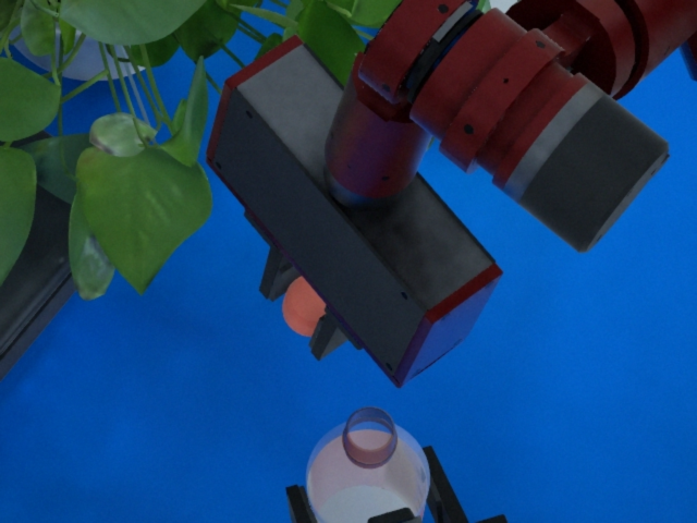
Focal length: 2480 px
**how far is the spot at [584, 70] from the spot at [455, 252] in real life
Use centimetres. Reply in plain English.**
Approximately 12.0 cm.

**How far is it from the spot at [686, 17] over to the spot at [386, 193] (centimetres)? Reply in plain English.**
I get 15.3 cm.

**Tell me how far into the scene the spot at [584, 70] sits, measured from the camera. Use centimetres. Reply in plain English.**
104.2 cm or so.

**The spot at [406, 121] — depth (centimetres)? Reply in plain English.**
Its depth is about 103.5 cm.

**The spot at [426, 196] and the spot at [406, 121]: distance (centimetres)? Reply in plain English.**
roughly 9.8 cm

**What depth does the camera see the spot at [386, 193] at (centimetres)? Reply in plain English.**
That's 109.7 cm.

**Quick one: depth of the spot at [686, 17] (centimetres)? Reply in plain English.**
That's 109.2 cm.

